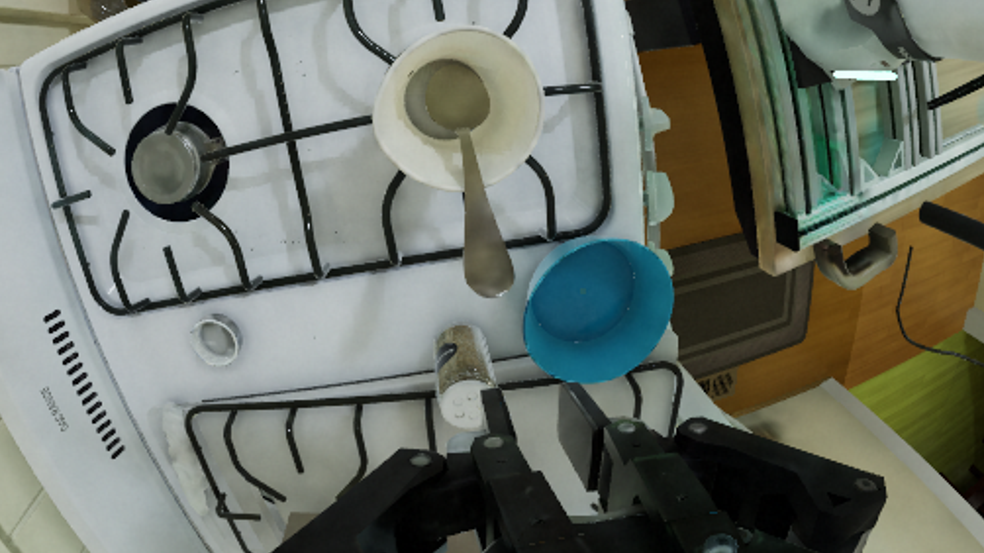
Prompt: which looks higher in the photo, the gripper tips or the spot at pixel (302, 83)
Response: the spot at pixel (302, 83)

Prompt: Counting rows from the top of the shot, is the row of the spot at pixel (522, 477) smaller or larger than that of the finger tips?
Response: larger

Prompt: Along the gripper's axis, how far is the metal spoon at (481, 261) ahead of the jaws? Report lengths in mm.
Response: 70

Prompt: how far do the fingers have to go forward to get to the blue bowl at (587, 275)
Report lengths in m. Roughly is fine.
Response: 0.23

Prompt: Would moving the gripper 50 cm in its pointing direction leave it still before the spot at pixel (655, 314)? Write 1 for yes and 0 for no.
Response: 0

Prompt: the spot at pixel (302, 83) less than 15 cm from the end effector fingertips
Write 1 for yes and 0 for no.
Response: 0

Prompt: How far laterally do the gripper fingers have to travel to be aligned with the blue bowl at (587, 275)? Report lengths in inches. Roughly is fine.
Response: 4 right

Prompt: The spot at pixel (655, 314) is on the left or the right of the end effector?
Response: right

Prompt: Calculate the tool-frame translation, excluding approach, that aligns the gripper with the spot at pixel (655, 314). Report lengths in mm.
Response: 149 right, 18 down

